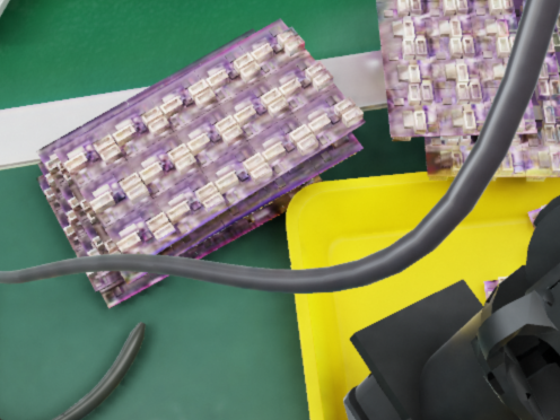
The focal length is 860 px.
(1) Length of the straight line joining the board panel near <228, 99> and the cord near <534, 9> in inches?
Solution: 13.2
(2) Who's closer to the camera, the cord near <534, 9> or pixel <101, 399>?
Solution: cord near <534, 9>
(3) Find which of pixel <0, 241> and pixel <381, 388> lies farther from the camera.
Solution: pixel <0, 241>
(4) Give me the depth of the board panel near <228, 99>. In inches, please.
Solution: 17.8
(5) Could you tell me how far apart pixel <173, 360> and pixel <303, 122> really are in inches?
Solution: 5.8
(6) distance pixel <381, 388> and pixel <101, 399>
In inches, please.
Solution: 6.7
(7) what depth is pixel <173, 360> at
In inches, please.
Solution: 18.5
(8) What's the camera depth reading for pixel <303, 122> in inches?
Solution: 17.7
